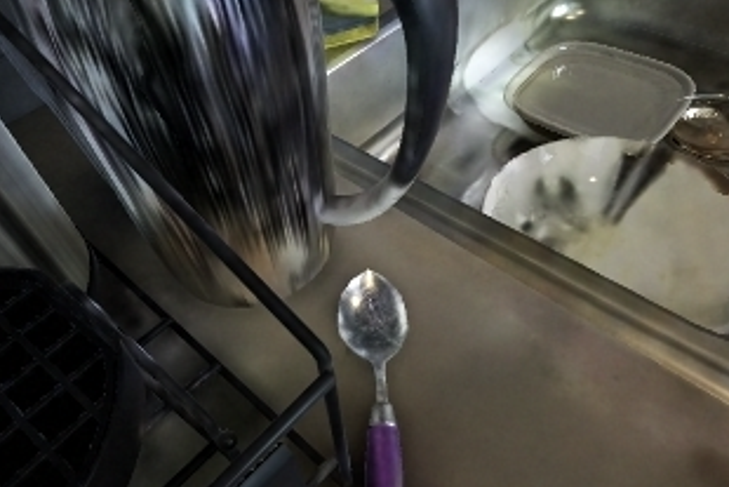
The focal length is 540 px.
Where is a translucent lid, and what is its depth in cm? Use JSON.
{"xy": [596, 97], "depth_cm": 55.1}
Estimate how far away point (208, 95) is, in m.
0.185
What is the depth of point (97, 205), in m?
0.359
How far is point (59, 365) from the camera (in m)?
0.175
